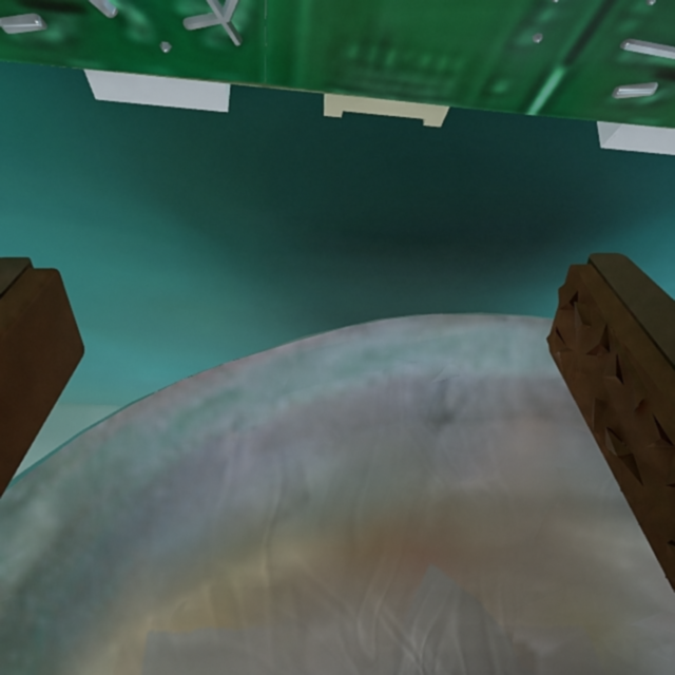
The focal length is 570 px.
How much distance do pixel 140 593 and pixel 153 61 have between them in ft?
0.289

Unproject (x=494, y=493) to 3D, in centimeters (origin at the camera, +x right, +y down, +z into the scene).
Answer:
(3.6, 3.6, 13.0)

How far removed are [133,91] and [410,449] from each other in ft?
0.299

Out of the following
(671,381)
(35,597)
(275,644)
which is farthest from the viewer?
(275,644)

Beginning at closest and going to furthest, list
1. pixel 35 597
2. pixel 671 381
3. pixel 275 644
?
pixel 671 381 → pixel 35 597 → pixel 275 644

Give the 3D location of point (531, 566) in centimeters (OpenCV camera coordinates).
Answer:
(4.5, 5.4, 13.3)

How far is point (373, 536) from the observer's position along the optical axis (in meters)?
0.132

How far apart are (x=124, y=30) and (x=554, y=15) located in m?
0.045

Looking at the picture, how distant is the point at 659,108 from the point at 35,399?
8.1 centimetres

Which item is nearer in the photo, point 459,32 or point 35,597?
point 459,32

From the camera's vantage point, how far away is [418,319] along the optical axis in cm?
13.1

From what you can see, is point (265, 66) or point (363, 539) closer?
point (265, 66)

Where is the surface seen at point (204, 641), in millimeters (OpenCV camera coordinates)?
(-26, 60, 111)

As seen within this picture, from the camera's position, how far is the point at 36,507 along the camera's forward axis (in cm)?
9.8

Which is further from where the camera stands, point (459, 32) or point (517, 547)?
point (517, 547)

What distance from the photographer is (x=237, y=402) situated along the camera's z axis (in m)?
0.120

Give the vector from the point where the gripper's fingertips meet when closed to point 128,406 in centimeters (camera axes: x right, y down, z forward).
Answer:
(-3.9, 1.7, 4.5)

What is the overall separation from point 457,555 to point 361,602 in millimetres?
25

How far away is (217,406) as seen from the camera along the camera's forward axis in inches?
4.66

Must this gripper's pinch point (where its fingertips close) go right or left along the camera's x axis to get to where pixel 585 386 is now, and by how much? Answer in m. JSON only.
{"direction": "right", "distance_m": 0.029}

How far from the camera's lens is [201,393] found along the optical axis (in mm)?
119

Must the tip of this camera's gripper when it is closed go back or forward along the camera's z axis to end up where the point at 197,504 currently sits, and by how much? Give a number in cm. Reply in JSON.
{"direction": "forward", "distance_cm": 4.4}

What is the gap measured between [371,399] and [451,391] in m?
0.018

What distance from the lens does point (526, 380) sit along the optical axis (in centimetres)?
12.5

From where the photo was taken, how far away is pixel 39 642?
0.291ft

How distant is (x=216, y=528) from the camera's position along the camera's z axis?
0.375ft

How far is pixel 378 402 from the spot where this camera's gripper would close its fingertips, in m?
0.063
